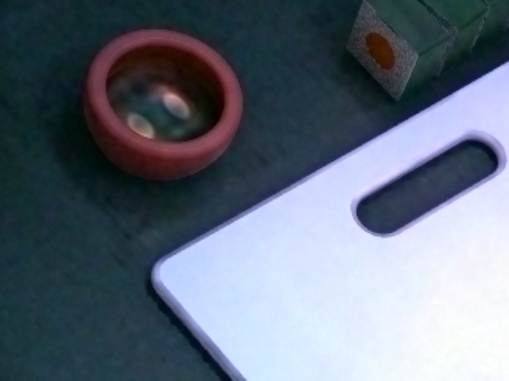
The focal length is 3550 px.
> how far is it the red rimmed round bowl @ 181,126 to the green blocks @ 402,31
Answer in meters. Number only.
0.11
> What does the red rimmed round bowl @ 181,126 measure across? Answer in meters. Number only.
0.07
> Camera distance of the red rimmed round bowl @ 181,126? Answer in meters. Number only.
1.55
